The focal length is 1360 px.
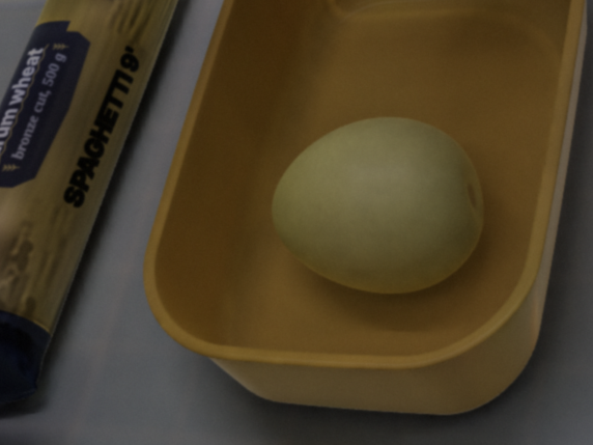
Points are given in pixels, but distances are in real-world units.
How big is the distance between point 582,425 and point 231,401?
148 mm

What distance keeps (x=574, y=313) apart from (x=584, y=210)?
4.9 centimetres

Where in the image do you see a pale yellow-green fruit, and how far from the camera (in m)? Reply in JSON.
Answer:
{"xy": [356, 224], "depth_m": 0.526}

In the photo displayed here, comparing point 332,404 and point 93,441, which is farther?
point 93,441

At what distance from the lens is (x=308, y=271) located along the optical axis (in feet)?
1.96

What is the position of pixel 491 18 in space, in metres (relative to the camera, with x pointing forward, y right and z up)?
(0.640, 0.092, 0.096)

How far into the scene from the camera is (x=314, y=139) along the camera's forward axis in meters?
0.64

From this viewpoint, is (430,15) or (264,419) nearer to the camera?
(264,419)

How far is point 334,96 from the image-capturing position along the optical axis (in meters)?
0.65

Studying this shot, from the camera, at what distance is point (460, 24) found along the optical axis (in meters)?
0.64

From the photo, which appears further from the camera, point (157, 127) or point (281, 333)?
point (157, 127)

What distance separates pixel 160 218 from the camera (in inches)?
21.87

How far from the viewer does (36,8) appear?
76.2 cm

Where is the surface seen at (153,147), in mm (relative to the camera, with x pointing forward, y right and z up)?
(673, -71, 37)

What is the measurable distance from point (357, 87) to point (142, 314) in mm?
147

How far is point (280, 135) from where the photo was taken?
0.64 m

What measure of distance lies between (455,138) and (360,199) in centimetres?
10.1

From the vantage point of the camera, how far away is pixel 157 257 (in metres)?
0.55
